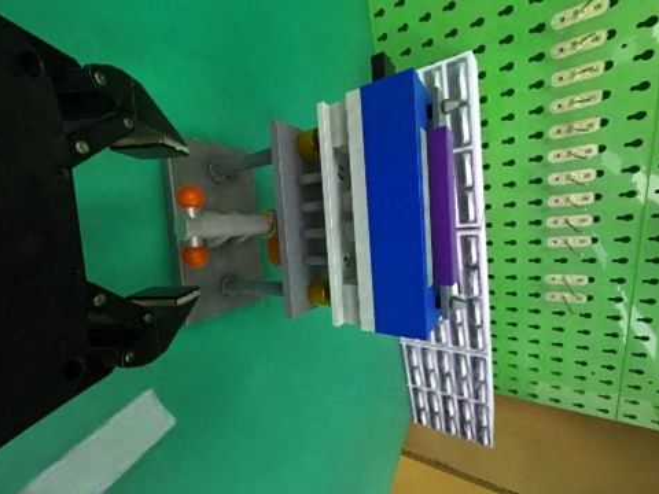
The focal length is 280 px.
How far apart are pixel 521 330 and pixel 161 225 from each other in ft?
3.01

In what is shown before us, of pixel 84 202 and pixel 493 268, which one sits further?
pixel 493 268

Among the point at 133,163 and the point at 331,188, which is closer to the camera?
the point at 331,188

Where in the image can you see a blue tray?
(405,233)

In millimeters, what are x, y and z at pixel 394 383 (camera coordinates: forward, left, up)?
(775, -180, -379)

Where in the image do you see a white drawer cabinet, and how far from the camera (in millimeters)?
(464,386), 763 millimeters

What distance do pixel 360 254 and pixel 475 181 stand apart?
1.649 ft

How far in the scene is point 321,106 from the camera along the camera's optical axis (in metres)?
0.18

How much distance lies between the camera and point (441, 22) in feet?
2.03

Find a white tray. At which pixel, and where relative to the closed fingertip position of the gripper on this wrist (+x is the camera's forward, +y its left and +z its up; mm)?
[346, 305], offset (36, -98, -53)

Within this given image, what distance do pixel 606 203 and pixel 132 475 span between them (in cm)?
89.1

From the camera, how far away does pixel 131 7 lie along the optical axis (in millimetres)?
234

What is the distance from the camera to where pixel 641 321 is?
25.99 inches

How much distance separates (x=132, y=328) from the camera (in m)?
0.11

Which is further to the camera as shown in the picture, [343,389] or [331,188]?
[343,389]

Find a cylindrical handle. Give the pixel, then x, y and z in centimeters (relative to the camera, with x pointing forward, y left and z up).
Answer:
(194,253), at (16.7, 8.3, -0.4)

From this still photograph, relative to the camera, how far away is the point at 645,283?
0.63 metres

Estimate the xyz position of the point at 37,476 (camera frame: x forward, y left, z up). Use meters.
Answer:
(0.179, 0.196, -0.154)

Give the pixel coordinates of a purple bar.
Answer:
[446, 207]

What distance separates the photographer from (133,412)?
22.9 cm

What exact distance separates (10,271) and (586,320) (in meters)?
0.98

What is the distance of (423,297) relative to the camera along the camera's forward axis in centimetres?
15.5
